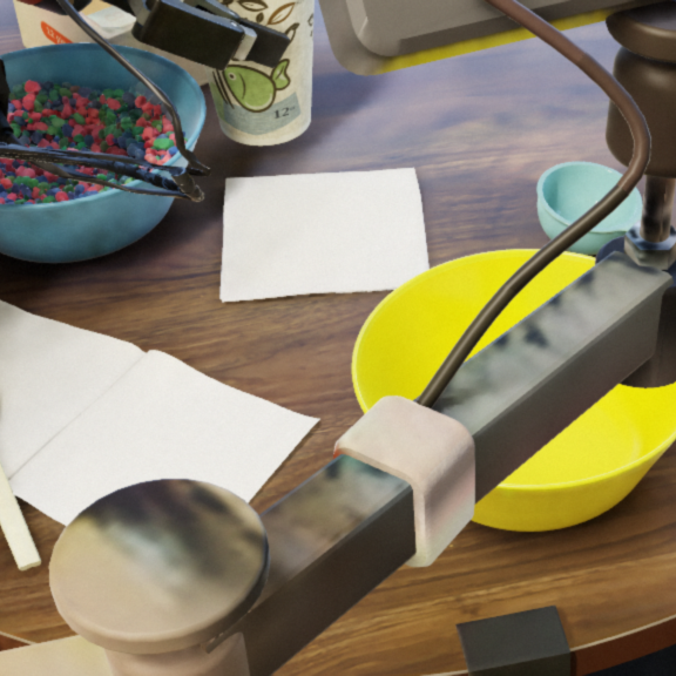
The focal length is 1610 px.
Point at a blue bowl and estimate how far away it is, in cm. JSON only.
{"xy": [67, 242], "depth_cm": 92.3}
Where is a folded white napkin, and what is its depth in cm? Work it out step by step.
Location: (324, 224)
Endpoints: (223, 240), (424, 228)
Size in pixels = sqrt((424 - 223)**2 + (240 - 228)**2) = 201 px
Actual size ~ 12.1 cm
Depth = focal length * actual size / size in pixels = 1610 * 12.1 / 201 = 96.9 cm
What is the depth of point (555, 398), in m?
0.417
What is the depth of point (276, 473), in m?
0.827
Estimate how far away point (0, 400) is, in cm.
86.2
